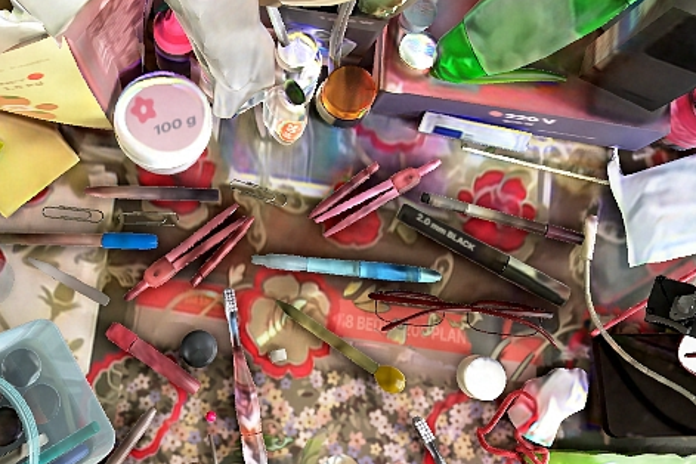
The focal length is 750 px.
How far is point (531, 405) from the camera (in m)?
0.54
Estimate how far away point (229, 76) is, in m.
0.40
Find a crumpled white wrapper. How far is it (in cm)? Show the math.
Location: (571, 383)
Edges: (520, 434), (578, 368)
Size in the image = √((578 - 520)² + (434 - 368)²) = 88 px
Real size ≈ 6.5 cm
Depth = focal length × real size / size in the image = 750 × 6.5 / 88 = 55.4 cm
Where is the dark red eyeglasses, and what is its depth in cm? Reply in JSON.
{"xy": [507, 316], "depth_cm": 52.6}
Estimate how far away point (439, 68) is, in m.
0.54
